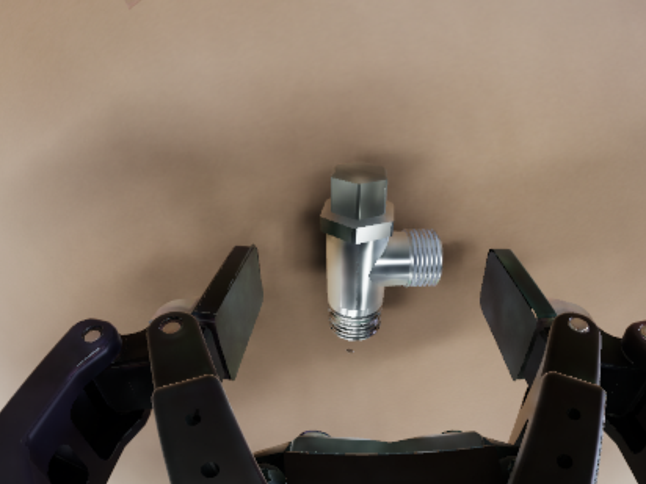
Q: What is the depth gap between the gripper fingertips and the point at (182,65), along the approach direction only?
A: 8 mm or so.
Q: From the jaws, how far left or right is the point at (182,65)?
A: Around 63 mm left.
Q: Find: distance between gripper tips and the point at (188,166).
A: About 73 mm.
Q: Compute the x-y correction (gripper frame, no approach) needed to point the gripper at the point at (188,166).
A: Shift 64 mm left and 33 mm up.
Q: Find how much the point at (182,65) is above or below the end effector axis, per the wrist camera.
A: Estimate: 68 mm up.
